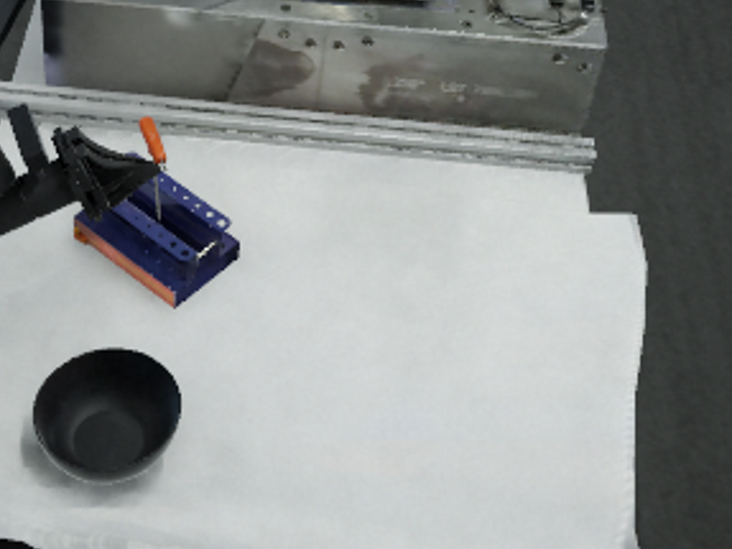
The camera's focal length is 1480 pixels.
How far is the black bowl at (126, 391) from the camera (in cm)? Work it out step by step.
True size ~ 16.9 cm
Opposite edges: (33, 414), (181, 414)
Apparent size = 181 - 33 = 148 px
Distance = focal length * true size / apparent size = 1480 * 16.9 / 148 = 169.0 cm
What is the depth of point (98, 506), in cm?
166.2
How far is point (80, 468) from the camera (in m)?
1.641
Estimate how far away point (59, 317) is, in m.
1.873
